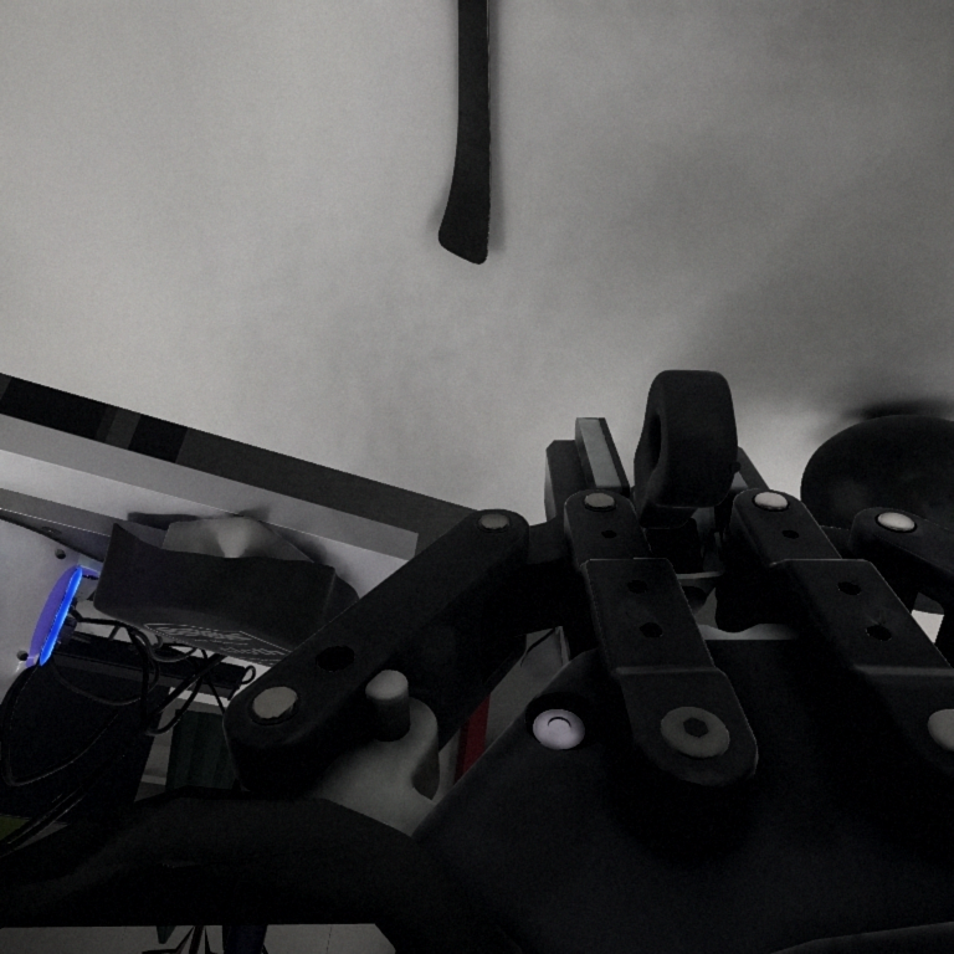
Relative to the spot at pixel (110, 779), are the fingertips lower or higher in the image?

higher

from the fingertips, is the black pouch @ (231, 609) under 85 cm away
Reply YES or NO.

YES

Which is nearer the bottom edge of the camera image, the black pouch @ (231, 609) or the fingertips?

the black pouch @ (231, 609)

